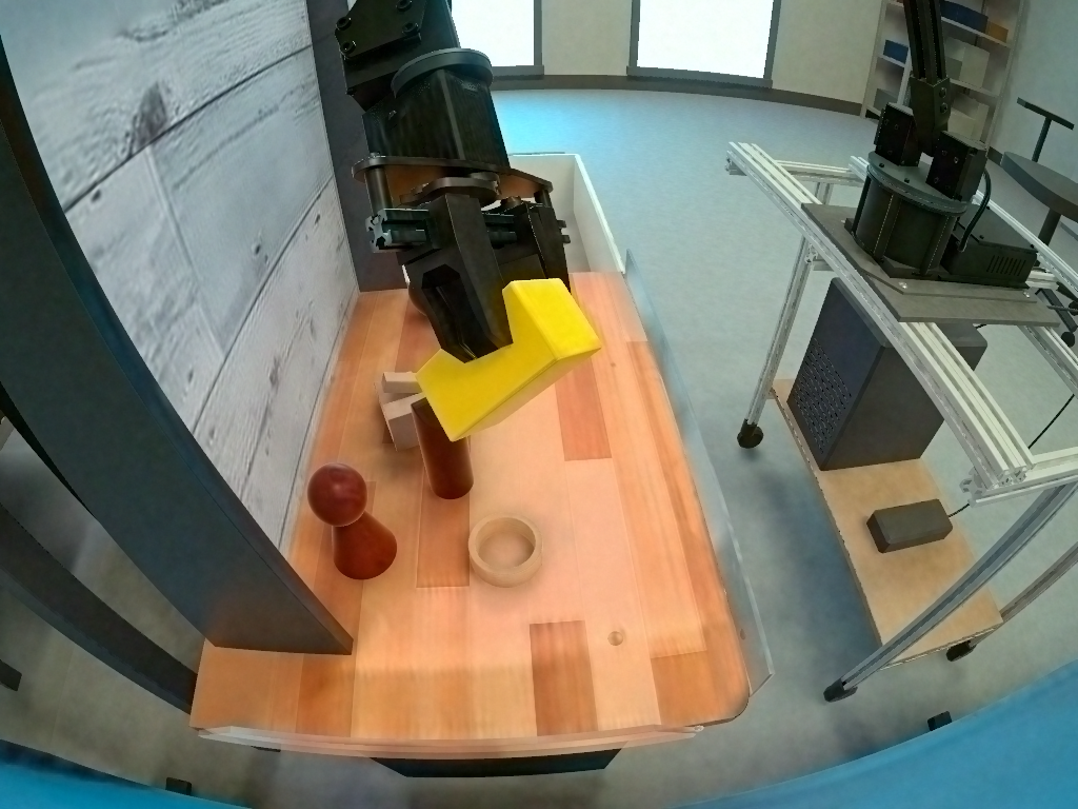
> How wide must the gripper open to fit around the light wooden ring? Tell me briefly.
Just about 1.5 inches.
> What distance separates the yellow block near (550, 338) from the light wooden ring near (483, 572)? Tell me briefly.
About 6.2 inches, straight-line.
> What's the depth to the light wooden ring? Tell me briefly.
About 11.0 inches.
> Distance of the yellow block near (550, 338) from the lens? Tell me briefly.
Estimated at 6.6 inches.
